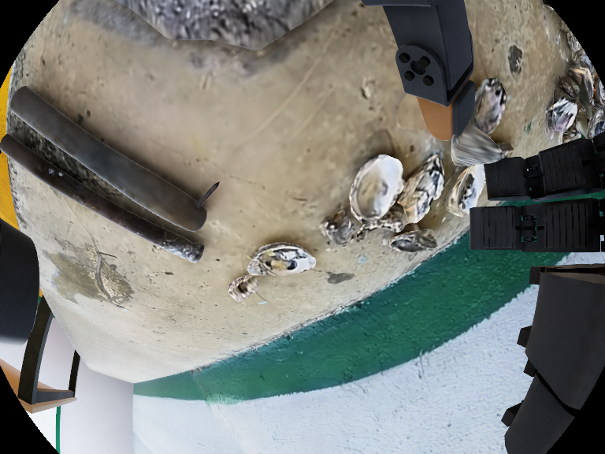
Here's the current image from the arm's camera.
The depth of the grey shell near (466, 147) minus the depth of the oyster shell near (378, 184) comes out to -3.0 inches.
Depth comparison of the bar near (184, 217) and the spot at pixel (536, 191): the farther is the bar near (184, 217).
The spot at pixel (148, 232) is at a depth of 6.4 inches.
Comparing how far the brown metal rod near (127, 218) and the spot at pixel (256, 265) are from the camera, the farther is the spot at pixel (256, 265).
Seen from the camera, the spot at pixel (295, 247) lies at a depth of 8.1 inches.
